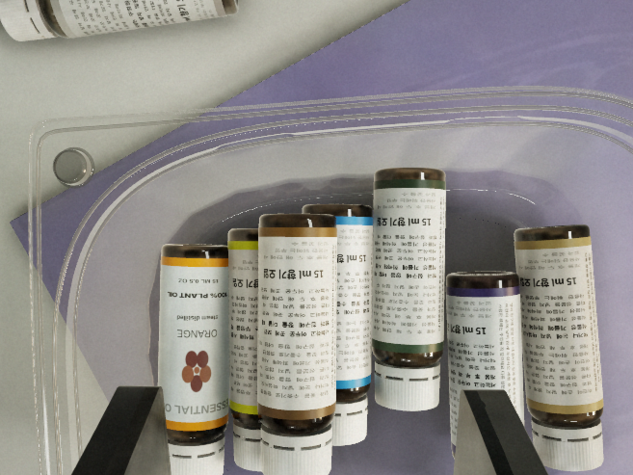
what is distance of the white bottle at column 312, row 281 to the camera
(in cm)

I'd estimate 17.9 cm.

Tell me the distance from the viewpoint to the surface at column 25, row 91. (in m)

The camera is 0.228 m from the surface at column 25, row 91.

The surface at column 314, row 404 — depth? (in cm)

The depth is 17.9 cm.

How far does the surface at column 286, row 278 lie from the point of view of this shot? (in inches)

7.0 in.

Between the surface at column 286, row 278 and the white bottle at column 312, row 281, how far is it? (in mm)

approx 8 mm

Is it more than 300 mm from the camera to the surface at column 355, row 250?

no

